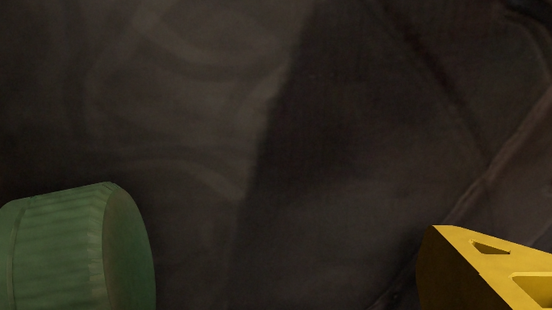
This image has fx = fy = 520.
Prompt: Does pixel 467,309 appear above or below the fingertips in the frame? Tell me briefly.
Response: Pixel 467,309 appears below the fingertips in the frame.

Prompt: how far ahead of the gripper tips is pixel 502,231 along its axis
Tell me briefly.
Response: About 0.6 centimetres.

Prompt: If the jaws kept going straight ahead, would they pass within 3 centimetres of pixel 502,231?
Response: Nope

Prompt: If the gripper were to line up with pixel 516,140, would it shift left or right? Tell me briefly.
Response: It's right for pixel 516,140.

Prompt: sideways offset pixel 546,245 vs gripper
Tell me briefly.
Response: 6.8 centimetres right or so.

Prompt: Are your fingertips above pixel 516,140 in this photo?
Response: Nope.

